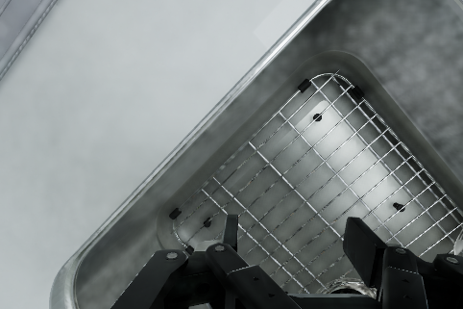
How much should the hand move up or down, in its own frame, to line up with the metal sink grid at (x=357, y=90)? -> 8.0 cm up
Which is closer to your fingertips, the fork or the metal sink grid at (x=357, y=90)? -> The metal sink grid
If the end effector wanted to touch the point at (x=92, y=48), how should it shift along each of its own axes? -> 12.7 cm left, 10.4 cm up, 6.3 cm forward
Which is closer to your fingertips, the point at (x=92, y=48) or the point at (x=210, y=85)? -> The point at (x=210, y=85)
